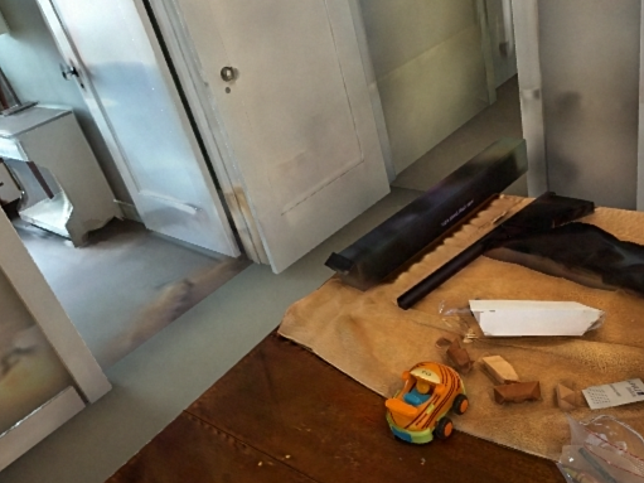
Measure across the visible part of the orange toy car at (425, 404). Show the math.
Physical size ≈ 11.7 cm
Endpoints: (406, 439), (448, 367)
Size in the image = √((448 − 406)² + (439 − 367)²) = 83 px
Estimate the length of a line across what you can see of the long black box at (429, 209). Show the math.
Physical size ≈ 9.2 cm
Endpoints: (420, 195), (445, 231)
Size in the image = √((445 − 420)² + (231 − 195)²) = 44 px
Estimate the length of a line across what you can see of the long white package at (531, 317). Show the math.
Physical size ≈ 19.3 cm
Endpoints: (476, 317), (604, 317)
Size in the image = 604 − 476 = 128 px
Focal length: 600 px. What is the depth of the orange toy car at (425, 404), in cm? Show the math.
Distance from the camera = focal length × physical size ÷ size in the image = 600 × 11.7 ÷ 83 = 84.6 cm
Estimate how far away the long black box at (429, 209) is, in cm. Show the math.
Distance from the camera = focal length × physical size ÷ size in the image = 600 × 9.2 ÷ 44 = 125.5 cm
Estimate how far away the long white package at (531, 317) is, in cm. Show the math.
Distance from the camera = focal length × physical size ÷ size in the image = 600 × 19.3 ÷ 128 = 90.5 cm
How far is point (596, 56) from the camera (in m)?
2.133
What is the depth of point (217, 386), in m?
1.012
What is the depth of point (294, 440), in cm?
87.8
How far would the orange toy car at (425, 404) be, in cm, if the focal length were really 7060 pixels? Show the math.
Distance from the camera = focal length × physical size ÷ size in the image = 7060 × 11.7 ÷ 83 = 995.2 cm
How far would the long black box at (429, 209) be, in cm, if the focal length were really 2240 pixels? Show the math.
Distance from the camera = focal length × physical size ÷ size in the image = 2240 × 9.2 ÷ 44 = 468.4 cm
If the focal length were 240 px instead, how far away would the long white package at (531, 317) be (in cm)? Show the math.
Distance from the camera = focal length × physical size ÷ size in the image = 240 × 19.3 ÷ 128 = 36.2 cm
